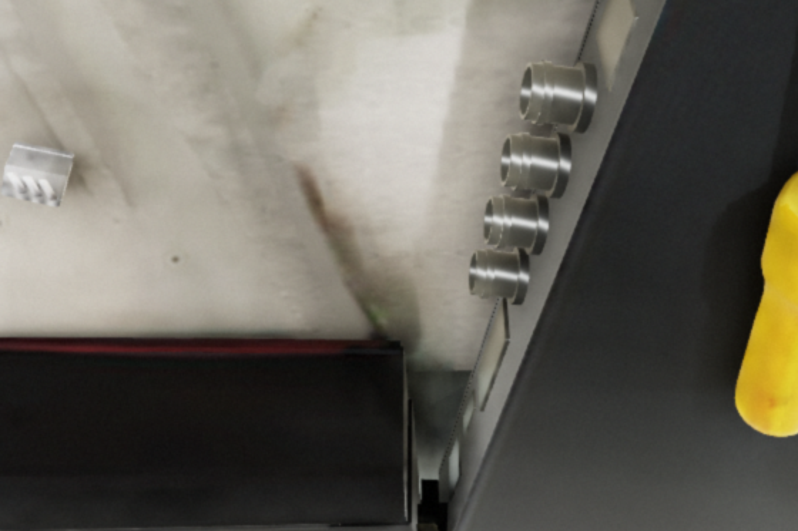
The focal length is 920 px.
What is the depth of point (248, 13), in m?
0.157
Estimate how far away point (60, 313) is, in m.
0.217
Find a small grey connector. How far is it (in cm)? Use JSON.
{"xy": [26, 164], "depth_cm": 17.5}
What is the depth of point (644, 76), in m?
0.115
